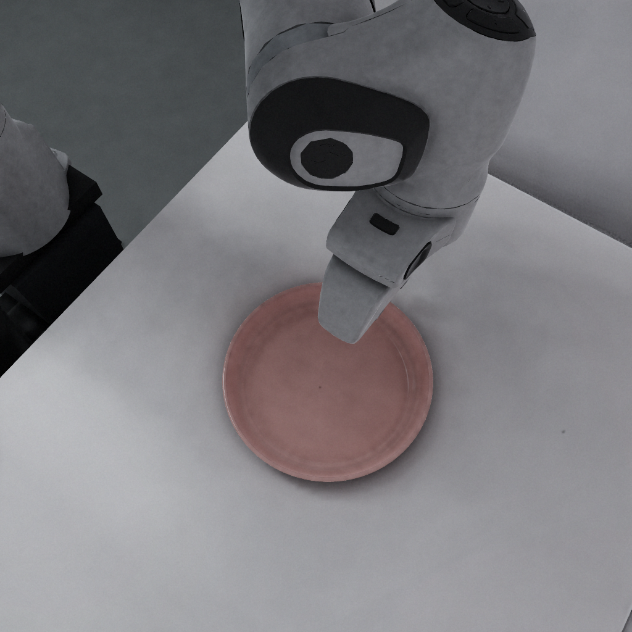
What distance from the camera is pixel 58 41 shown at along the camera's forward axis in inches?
73.14

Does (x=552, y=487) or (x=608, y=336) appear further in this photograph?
(x=608, y=336)

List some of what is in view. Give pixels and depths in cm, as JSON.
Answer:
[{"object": "pink plate", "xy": [376, 392], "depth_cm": 60.0}]

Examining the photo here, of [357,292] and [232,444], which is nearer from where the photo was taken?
[357,292]

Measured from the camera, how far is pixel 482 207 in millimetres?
694

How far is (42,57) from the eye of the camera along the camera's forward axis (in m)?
1.831

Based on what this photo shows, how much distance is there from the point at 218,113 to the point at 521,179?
3.896 feet

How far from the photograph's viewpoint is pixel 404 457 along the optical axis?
578 millimetres

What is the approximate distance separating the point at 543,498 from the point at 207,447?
0.308 meters

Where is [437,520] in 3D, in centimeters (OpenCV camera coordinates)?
(10.7, 18.0, 55.4)

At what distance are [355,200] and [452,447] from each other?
0.845ft

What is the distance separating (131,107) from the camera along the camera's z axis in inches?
68.75

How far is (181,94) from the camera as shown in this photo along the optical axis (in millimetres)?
1764

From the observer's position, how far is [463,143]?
0.397 meters

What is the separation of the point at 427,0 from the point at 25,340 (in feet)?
2.065

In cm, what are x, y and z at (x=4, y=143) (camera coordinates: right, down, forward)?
(-31.2, -17.3, 63.0)

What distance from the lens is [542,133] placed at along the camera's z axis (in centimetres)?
66.3

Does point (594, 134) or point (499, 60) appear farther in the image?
point (594, 134)
